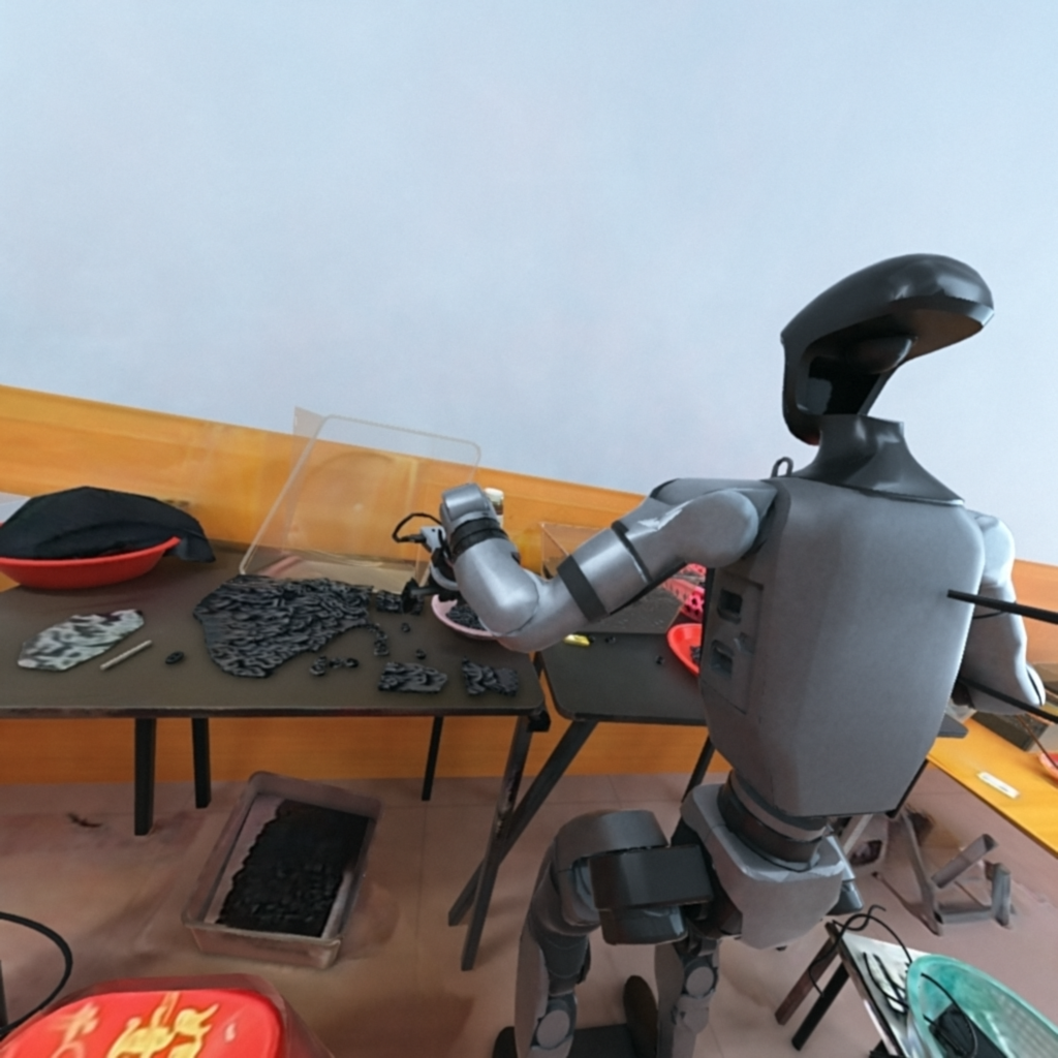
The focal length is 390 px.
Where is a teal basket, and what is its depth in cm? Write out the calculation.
Position in the image: (991, 998)
Endpoints: (909, 1044), (962, 961)
Apparent span = √((962 − 909)² + (1044 − 961)²) = 98 px
Real span ≈ 16.3 cm
Distance from the camera = focal length × real span ÷ apparent span = 390 × 16.3 ÷ 98 = 64.9 cm
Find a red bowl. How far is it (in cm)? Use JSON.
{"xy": [52, 570], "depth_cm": 56.1}
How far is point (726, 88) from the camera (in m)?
0.784
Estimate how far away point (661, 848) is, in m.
0.405
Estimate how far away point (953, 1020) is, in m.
0.593
